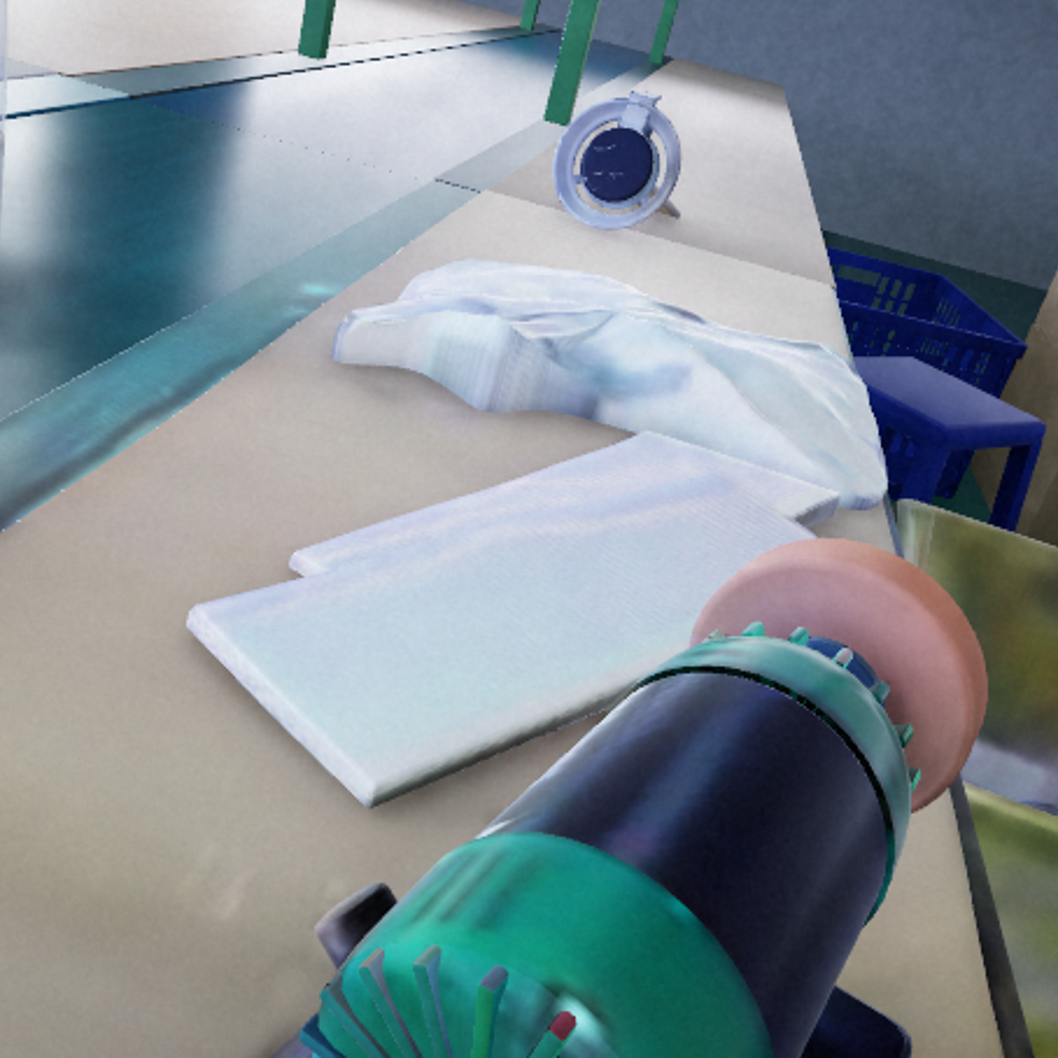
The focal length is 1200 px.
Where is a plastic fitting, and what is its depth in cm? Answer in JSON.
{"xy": [630, 166], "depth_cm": 119.5}
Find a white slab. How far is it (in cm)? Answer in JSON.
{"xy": [464, 611], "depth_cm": 44.7}
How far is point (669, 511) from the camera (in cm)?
55.8
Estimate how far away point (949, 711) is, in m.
0.286
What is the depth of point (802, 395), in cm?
72.0
